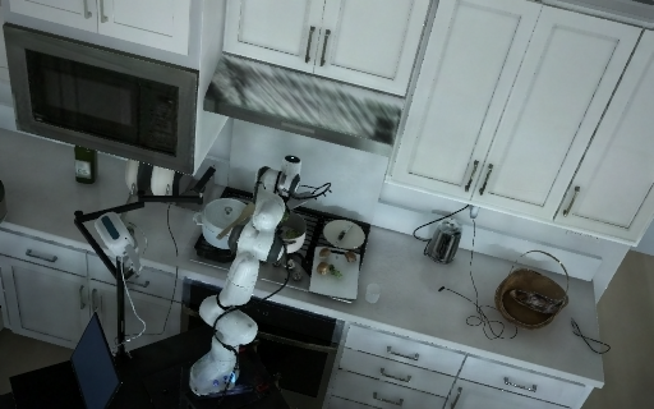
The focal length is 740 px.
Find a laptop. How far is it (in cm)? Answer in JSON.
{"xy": [93, 385], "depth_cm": 280.7}
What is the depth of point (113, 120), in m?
2.903
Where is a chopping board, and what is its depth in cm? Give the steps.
Location: (342, 292)
Endpoints: (311, 269), (358, 276)
Span in the image = √((358 - 311)² + (276 - 269)²) = 48 px
Physical span ≈ 21.7 cm
Distance from the camera = focal length · physical span / span in the image = 740 · 21.7 / 48 = 334.5 cm
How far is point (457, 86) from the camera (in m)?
2.830
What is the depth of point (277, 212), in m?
2.834
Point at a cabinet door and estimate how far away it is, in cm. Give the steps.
Location: (448, 148)
Endpoints: (418, 77), (506, 102)
Span in the image = √((506 - 418)² + (102 - 77)²) = 91 px
Physical span ≈ 35.2 cm
Distance from the camera = focal length · physical span / span in the image = 740 · 35.2 / 91 = 286.2 cm
